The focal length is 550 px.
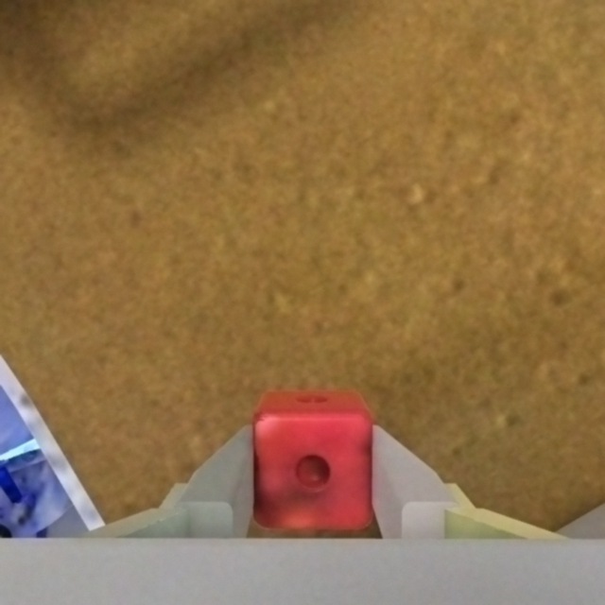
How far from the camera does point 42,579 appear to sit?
6.3 centimetres

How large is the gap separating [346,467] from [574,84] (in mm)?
330

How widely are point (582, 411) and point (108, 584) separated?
0.367 metres

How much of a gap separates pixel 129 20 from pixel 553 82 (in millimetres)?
280

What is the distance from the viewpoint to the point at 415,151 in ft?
1.181

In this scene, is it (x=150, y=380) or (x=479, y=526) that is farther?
(x=150, y=380)

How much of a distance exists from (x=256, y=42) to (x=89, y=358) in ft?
0.761

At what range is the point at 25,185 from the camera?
0.353 metres

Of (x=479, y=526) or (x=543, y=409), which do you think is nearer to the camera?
(x=479, y=526)

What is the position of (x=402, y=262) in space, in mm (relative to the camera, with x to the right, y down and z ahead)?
(65, -26, 360)

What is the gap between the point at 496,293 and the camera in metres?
0.361

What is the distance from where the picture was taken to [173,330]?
355mm

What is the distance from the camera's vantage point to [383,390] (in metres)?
0.359

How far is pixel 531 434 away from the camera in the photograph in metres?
0.362

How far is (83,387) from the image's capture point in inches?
13.93

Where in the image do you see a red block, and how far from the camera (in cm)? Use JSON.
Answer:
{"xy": [299, 475], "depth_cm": 15.4}

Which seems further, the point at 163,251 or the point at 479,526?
the point at 163,251

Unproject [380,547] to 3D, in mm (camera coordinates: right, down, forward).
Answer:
(10, 31, 71)
